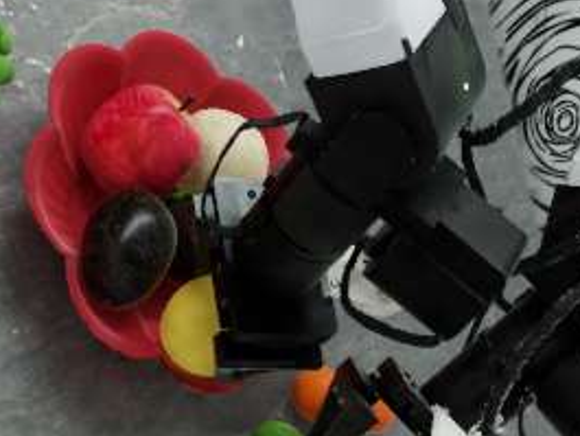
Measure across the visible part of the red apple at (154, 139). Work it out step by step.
Actual span ≈ 7.9 cm
Opposite edges: (83, 136), (203, 142)
Apparent span = √((203 - 83)² + (142 - 136)²) = 120 px
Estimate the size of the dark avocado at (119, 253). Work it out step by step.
Actual span ≈ 7.4 cm
Opposite edges: (85, 287), (166, 207)
Apparent span = √((166 - 85)² + (287 - 207)²) = 114 px
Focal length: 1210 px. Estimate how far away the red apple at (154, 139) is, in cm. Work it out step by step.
Distance from the camera = focal length · actual span / apparent span = 1210 · 7.9 / 120 = 79.7 cm
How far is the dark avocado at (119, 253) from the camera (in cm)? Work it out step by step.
Distance from the camera = focal length · actual span / apparent span = 1210 · 7.4 / 114 = 78.5 cm
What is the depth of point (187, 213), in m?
0.821
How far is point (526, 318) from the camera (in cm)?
78.7
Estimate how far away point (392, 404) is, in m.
0.806
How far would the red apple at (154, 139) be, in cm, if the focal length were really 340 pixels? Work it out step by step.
Distance from the camera = focal length · actual span / apparent span = 340 · 7.9 / 120 = 22.4 cm
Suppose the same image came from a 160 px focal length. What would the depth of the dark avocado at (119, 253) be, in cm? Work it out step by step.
Distance from the camera = focal length · actual span / apparent span = 160 · 7.4 / 114 = 10.4 cm
